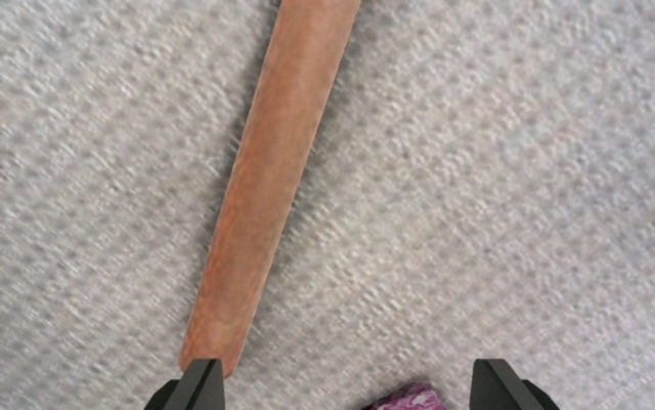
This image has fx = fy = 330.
point (401, 405) or the brown stick located at (294, 70) farther away - Point (401, 405)
estimated depth of point (296, 33) - 106 mm
depth to point (320, 16) - 105 mm
point (274, 158) distance from the brown stick located at (294, 70) - 29 mm
distance camera to point (195, 365) - 88 mm
distance camera to point (267, 121) - 112 mm
point (274, 158) z distance from camera - 115 mm
